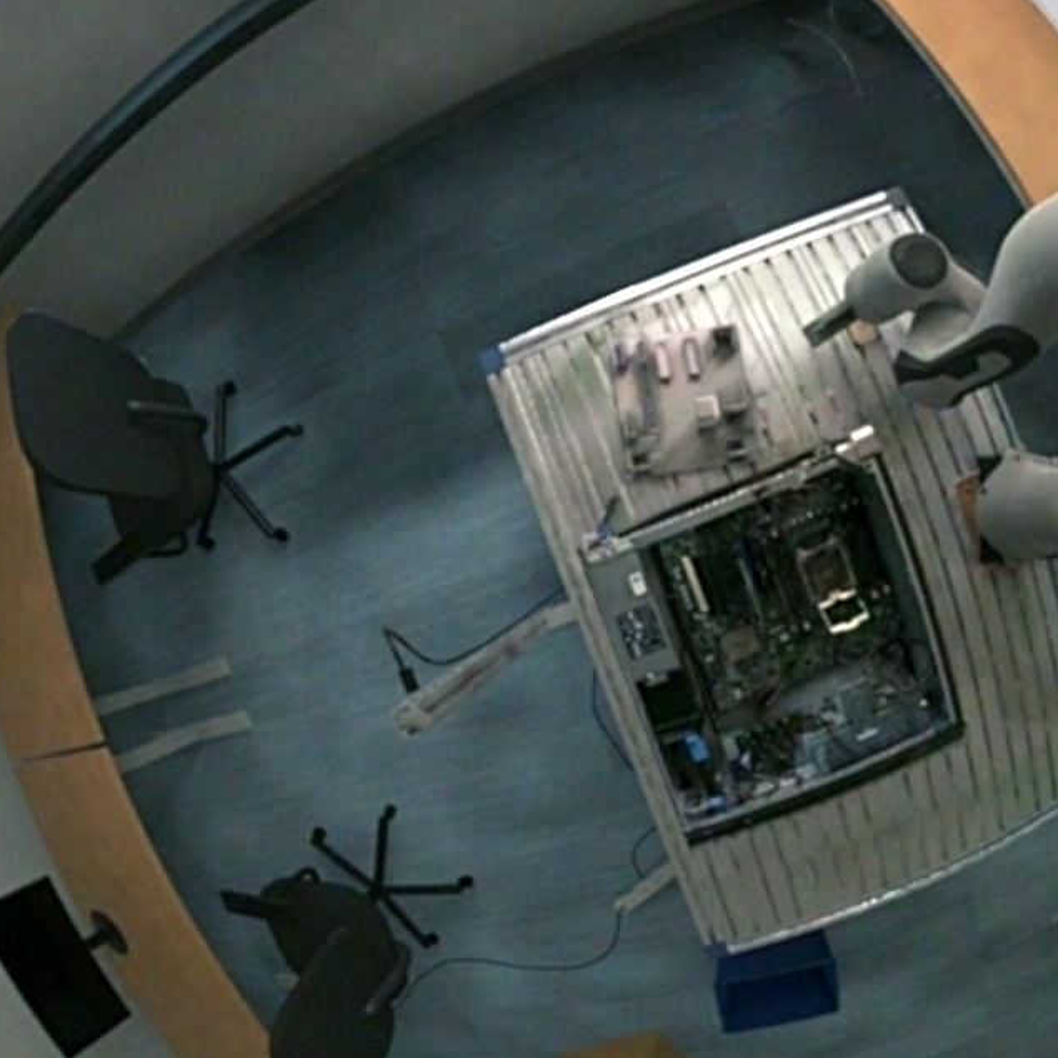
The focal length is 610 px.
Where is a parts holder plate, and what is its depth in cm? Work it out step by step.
Position in the image: (685, 360)
Opposite edges: (672, 333), (693, 469)
Size in pixels = √((693 - 672)² + (469 - 333)²) = 138 px
True size ≈ 21.7 cm
Depth = focal length · true size / size in pixels = 610 · 21.7 / 138 = 95.9 cm
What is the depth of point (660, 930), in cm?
162.0
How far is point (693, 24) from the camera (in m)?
1.790
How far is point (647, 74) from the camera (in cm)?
181.8
